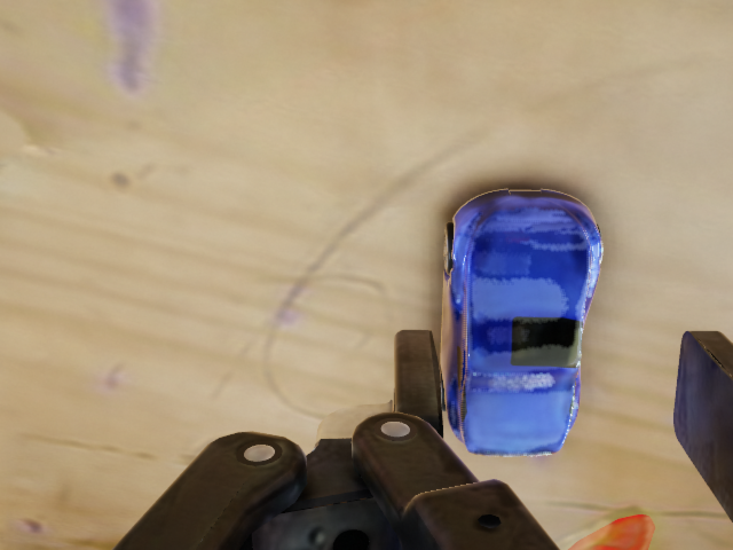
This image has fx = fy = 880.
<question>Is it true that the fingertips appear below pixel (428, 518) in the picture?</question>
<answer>No.</answer>
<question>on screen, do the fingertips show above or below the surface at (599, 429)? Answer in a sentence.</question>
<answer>The fingertips appear above the surface at (599, 429) in the picture.</answer>
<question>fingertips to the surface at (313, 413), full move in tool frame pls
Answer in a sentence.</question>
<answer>Move 5.1 centimetres to the left, 3.9 centimetres down and 5.8 centimetres forward.</answer>
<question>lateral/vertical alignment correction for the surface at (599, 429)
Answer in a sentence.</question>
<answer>2.8 centimetres to the right and 4.5 centimetres down should do it.</answer>
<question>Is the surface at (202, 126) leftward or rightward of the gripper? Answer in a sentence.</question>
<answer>For the surface at (202, 126), it's left.</answer>
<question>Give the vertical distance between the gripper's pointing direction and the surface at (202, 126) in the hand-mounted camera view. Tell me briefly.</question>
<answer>Just 4.2 centimetres up.</answer>
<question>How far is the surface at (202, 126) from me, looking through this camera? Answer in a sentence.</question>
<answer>The depth is 18.7 centimetres.</answer>
